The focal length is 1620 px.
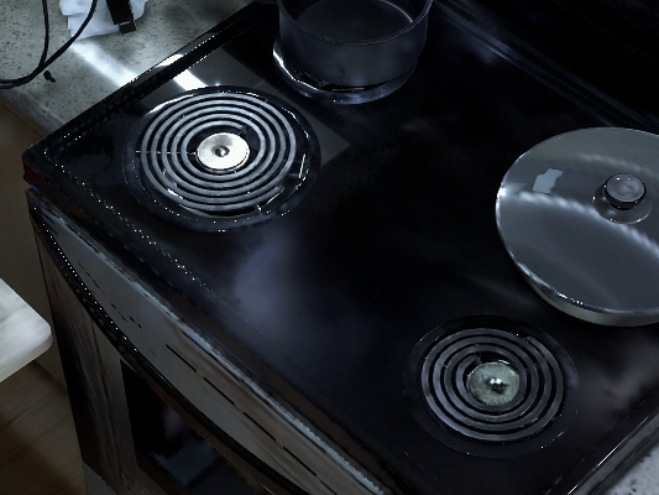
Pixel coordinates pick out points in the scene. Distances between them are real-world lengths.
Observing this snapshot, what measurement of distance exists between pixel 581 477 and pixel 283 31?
68.3 centimetres

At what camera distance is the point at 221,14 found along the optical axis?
2.16 metres

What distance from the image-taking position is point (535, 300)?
5.852ft

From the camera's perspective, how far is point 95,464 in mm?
2377

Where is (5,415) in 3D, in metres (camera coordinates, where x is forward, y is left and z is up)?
(2.779, 0.556, -0.287)

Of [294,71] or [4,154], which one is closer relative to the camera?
[294,71]

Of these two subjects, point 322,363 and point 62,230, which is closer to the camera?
point 322,363

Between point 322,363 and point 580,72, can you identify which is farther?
point 580,72

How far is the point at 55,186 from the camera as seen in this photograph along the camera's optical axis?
1.88 meters

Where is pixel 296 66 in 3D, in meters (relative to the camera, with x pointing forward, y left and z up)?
(2.049, 0.042, 0.229)

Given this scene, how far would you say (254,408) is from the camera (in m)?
1.81

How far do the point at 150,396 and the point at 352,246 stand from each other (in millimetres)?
373

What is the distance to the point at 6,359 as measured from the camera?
1846 millimetres

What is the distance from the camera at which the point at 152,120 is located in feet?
6.41

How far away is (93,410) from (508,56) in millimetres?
750

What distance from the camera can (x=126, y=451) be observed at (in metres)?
2.23

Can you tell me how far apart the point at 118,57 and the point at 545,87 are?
1.814ft
